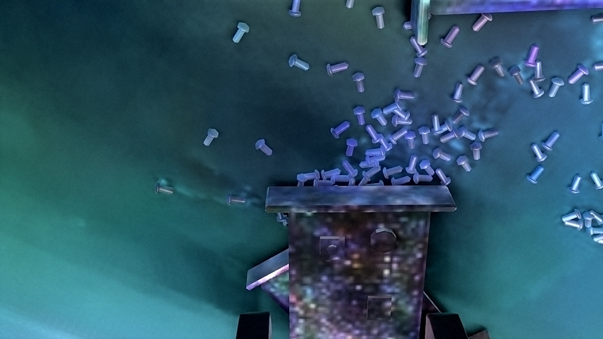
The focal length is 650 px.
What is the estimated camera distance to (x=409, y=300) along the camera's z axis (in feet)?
0.552

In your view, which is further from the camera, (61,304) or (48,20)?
(61,304)

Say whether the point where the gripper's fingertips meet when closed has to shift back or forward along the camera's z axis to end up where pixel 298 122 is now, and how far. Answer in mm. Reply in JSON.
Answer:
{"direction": "back", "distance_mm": 23}

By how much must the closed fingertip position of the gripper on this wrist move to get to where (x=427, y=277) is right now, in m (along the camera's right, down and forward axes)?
(0.023, -0.015, 0.005)

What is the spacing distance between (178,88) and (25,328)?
9.5 centimetres

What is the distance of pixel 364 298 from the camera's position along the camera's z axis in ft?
0.550

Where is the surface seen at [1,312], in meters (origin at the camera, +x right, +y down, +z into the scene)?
(-0.087, 0.042, 0.190)

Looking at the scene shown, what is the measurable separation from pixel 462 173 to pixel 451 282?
0.123 feet

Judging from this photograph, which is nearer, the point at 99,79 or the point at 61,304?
the point at 99,79

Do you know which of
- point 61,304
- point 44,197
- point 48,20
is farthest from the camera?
point 61,304

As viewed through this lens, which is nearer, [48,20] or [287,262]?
[48,20]

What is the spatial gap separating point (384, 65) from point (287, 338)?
9.3 cm

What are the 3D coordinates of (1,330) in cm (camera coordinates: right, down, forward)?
(-8.9, 4.8, 19.4)

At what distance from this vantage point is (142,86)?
150 millimetres

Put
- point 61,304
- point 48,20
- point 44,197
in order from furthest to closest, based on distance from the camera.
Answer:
point 61,304, point 44,197, point 48,20

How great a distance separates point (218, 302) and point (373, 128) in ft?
0.234

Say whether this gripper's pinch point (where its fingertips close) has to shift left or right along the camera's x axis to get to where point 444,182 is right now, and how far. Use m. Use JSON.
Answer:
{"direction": "right", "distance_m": 0.023}

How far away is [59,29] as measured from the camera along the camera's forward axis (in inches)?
5.60

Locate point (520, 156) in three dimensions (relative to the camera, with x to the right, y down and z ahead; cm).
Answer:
(5.4, -0.3, 16.2)

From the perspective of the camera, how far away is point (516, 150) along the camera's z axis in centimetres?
16.1

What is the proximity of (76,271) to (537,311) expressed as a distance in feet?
0.436

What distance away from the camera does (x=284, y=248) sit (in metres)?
0.178

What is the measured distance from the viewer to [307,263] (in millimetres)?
163

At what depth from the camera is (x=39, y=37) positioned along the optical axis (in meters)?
0.143

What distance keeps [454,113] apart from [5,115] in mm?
106

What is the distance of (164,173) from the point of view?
164mm

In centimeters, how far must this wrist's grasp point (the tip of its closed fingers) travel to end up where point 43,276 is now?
8.7
